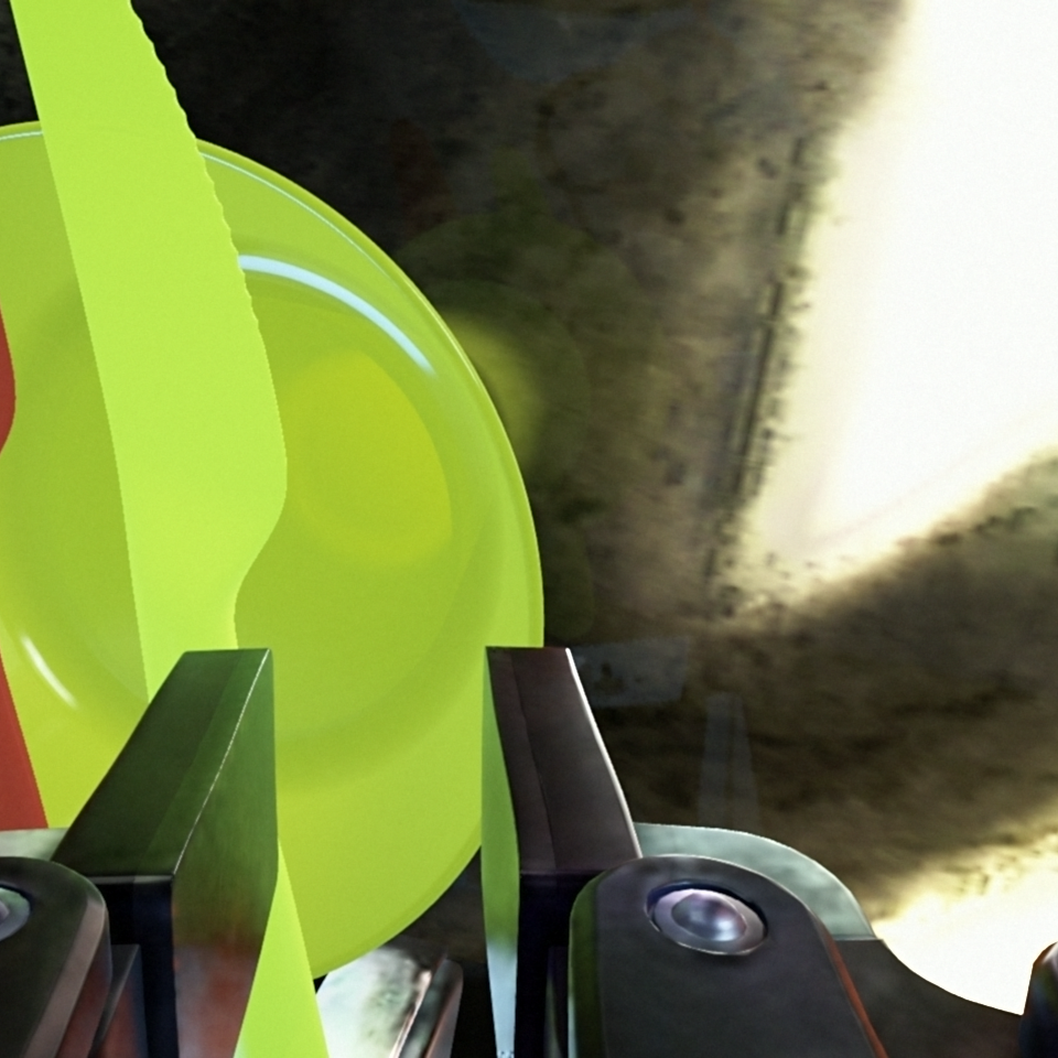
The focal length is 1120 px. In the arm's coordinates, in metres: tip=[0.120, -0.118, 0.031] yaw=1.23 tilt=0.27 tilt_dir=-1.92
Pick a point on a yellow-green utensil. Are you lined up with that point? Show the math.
Yellow-green utensil: at (169, 238)
Going straight down, the gripper lands at: (514, 573)
Error right in the image ≈ -0.037 m
Error up in the image ≈ 0.045 m
Image right, in the arm's axes = (cos(yaw), sin(yaw)) = (cos(1.23), sin(1.23)) = (0.334, 0.942)
Image up, in the arm's axes = (-sin(yaw), cos(yaw)) = (-0.942, 0.334)
Move = error right × image right + error up × image up = -0.037 × (0.334, 0.942) + 0.045 × (-0.942, 0.334) = (-0.055, -0.020) m
New position = tip + move = (0.120, -0.118) + (-0.055, -0.020) = (0.065, -0.138) m
Length of the move = √((-0.055)² + (-0.020)²) = 0.059 m
Lined up (within 0.02 m)? 0.059 ≥ 0.02, so no
